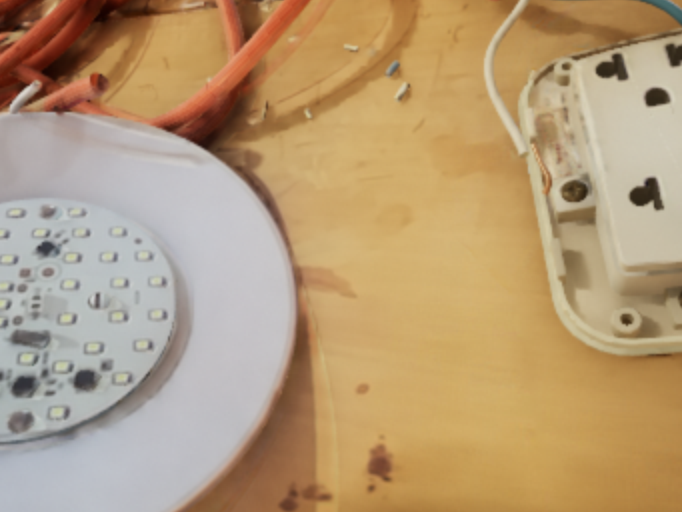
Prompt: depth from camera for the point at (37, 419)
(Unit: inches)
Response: The camera is 6.1 inches from the point at (37, 419).

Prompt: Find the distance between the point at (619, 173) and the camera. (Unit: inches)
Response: Maybe 6.0 inches.

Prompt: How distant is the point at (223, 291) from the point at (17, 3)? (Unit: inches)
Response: Close to 8.8 inches.

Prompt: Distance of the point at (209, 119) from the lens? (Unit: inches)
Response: It's 8.9 inches away.

